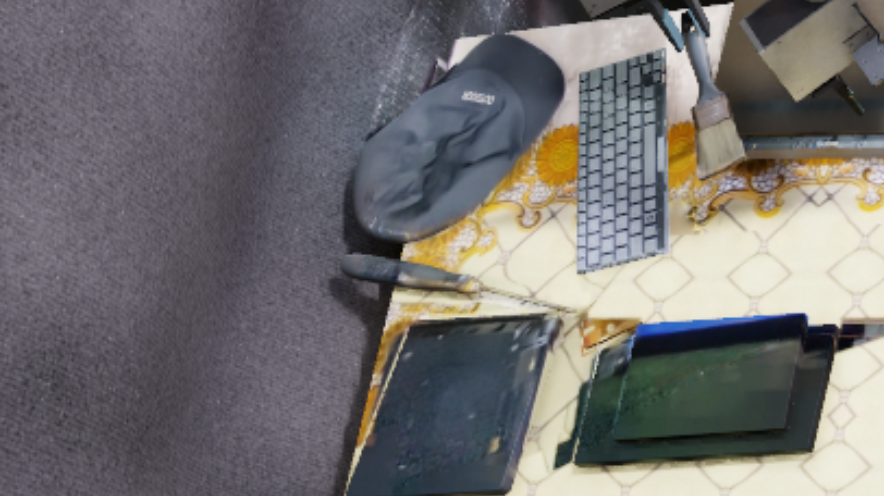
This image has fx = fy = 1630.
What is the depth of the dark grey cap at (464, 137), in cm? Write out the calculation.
True span: about 29.9 cm
Edge pixels: (361, 231), (552, 59)
Apparent span = sqrt((552 - 361)^2 + (231 - 59)^2) = 257 px
Depth = focal length * true span / apparent span = 1630 * 29.9 / 257 = 189.6 cm
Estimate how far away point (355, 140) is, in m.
1.991
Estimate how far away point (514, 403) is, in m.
1.695
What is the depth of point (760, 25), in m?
1.380
